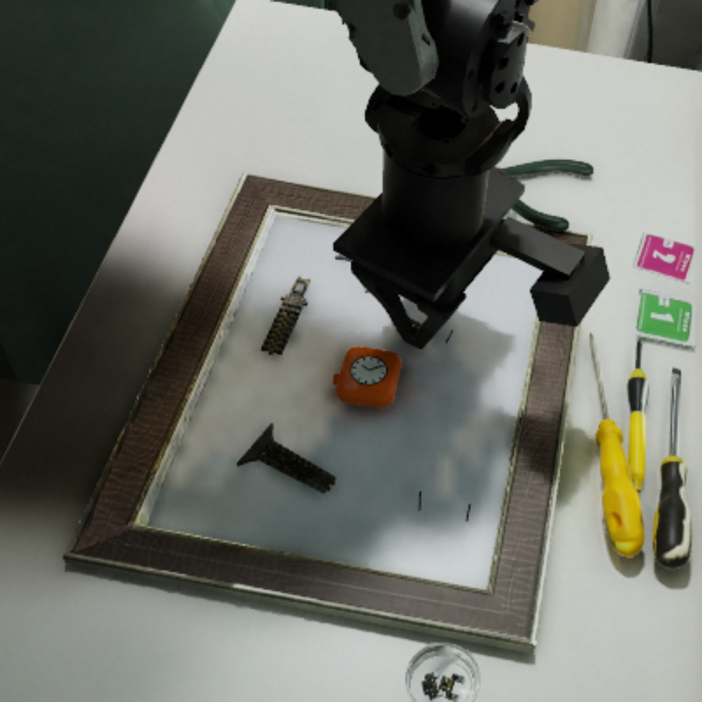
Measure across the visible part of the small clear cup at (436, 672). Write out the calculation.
Real size ≈ 3.6 cm
Opposite edges: (407, 672), (478, 672)
Size in the image = 478 − 407 = 71 px
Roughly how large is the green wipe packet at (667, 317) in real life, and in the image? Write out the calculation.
Real size ≈ 3.9 cm
Opposite edges: (639, 312), (694, 323)
Size in the image = √((694 − 639)² + (323 − 312)²) = 56 px
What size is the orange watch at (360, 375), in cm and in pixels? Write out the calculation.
Real size ≈ 3.6 cm
Opposite edges: (340, 372), (398, 381)
Size in the image = √((398 − 340)² + (381 − 372)²) = 59 px
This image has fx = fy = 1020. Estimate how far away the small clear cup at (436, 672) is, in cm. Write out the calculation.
Depth = focal length × real size / size in the image = 1020 × 3.6 / 71 = 51.7 cm
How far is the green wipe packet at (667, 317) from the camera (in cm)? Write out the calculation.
Depth = focal length × real size / size in the image = 1020 × 3.9 / 56 = 71.0 cm
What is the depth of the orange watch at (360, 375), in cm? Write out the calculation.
Depth = focal length × real size / size in the image = 1020 × 3.6 / 59 = 62.2 cm
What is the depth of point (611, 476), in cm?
59.7
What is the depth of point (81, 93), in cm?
105.0
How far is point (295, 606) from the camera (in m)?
0.543
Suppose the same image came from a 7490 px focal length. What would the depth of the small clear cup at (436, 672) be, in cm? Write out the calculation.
Depth = focal length × real size / size in the image = 7490 × 3.6 / 71 = 379.8 cm
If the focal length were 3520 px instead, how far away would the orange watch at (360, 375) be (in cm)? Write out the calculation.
Depth = focal length × real size / size in the image = 3520 × 3.6 / 59 = 214.8 cm
